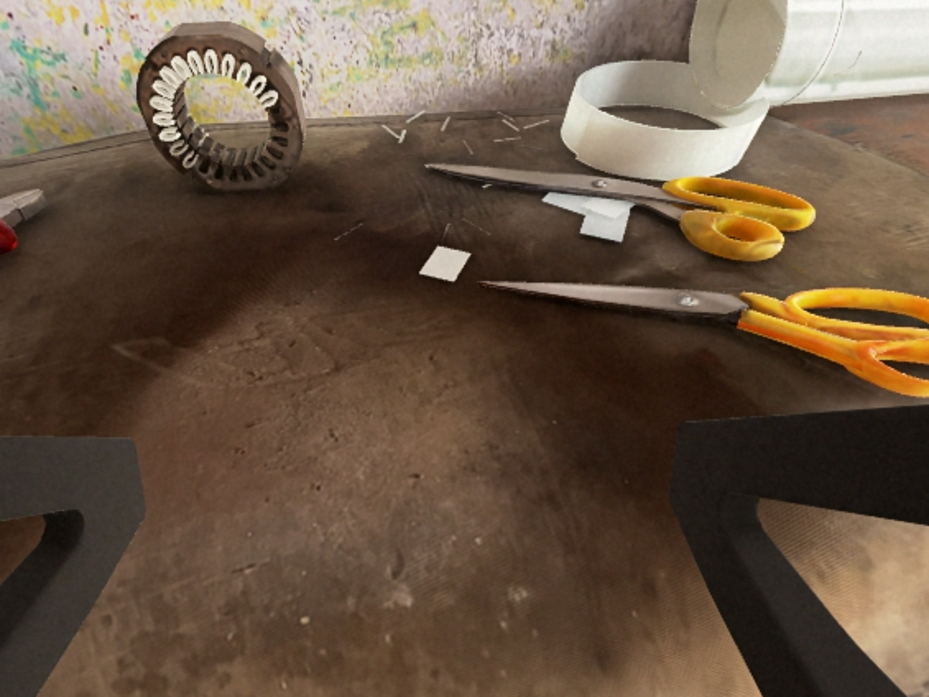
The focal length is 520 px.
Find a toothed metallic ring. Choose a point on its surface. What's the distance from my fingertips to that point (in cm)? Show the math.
Where the fingertips would meet: pixel (403, 470), depth ≈ 8.8 cm
Toothed metallic ring: pixel (165, 130), depth ≈ 33.9 cm
Forward = object depth - fingertip depth = 33.9 - 8.8 = 25.1 cm
Right of the fingertips ≈ -17.4 cm
Down from the fingertips ≈ -18.0 cm
Total distance = sqrt(forward^2 + right^2 + down^2) = sqrt(25.1^2 + (-17.4)^2 + (-18.0)^2) = 35.5 cm
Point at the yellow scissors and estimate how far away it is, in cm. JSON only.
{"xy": [849, 342], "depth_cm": 25.4}
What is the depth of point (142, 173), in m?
0.40
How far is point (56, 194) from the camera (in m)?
0.38
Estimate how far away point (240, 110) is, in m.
0.45
